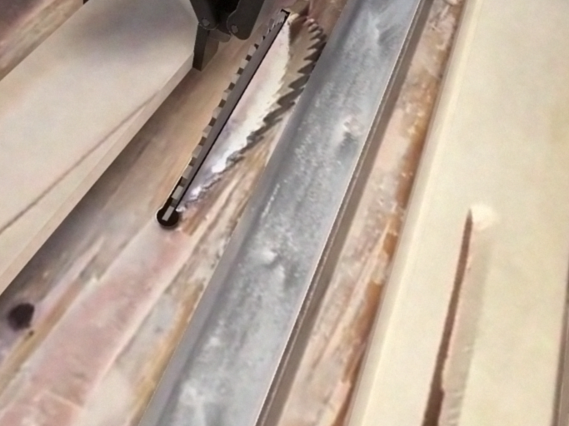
In the depth comparison of the spot at (476, 301) and the saw blade at (233, 93), the closer one is the spot at (476, 301).
The camera's distance to the large board at (484, 211) comes out to 37 cm.
The scene depth at the long metal bar at (275, 257) is 38 cm.
The spot at (543, 339) has a depth from the camera of 34 cm.
